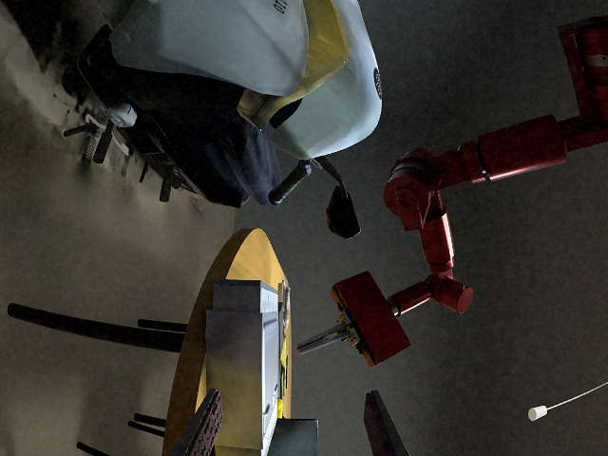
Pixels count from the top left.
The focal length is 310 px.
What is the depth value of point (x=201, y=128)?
It's 785 millimetres away.
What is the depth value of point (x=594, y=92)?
It's 216 millimetres away.
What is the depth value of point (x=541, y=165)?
It's 303 millimetres away.
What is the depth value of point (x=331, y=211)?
It's 685 millimetres away.
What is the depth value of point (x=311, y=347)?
It's 476 millimetres away.
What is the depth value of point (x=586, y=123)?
It's 248 millimetres away.
